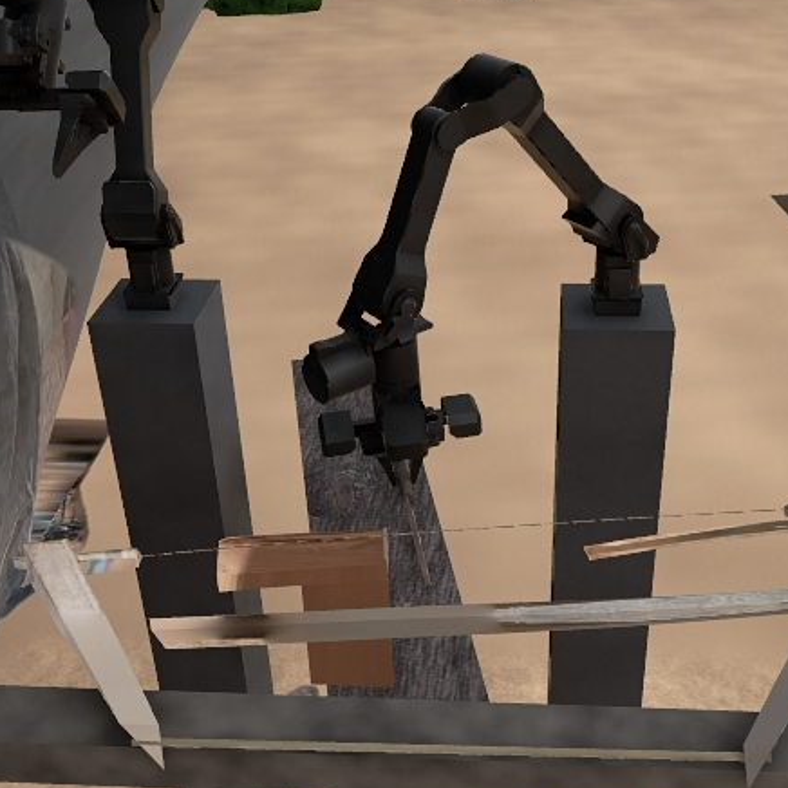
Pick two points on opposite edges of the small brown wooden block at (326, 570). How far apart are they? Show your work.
Real size ~ 15.2 cm
Edges: (217, 576), (388, 568)
Size in pixels = sqrt((388 - 217)**2 + (576 - 568)**2) = 171 px
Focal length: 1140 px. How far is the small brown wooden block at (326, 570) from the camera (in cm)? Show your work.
Depth = focal length * real size / size in pixels = 1140 * 15.2 / 171 = 101.3 cm
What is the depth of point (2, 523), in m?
2.064
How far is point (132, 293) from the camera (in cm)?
148.5
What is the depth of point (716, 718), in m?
0.879
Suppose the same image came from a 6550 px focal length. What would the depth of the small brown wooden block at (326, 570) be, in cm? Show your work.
Depth = focal length * real size / size in pixels = 6550 * 15.2 / 171 = 582.2 cm
